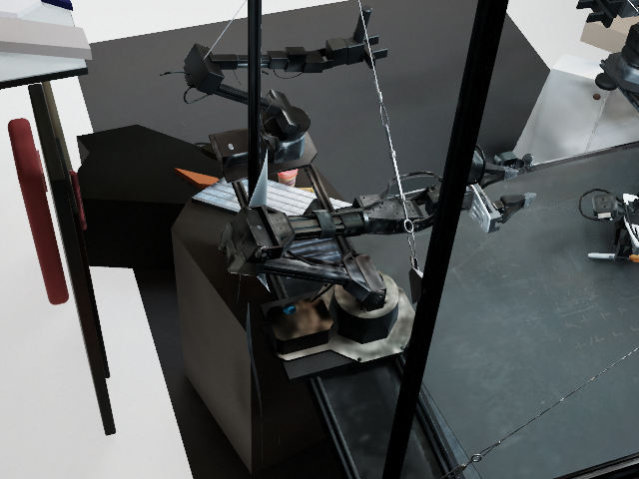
depth margin the surface at 545,242 over the surface at 369,293 ... 0.35 metres
Euclidean the surface at 369,293–the surface at 626,254 ... 0.62 metres
Distance (the surface at 280,128, the surface at 311,364) ... 0.59 metres
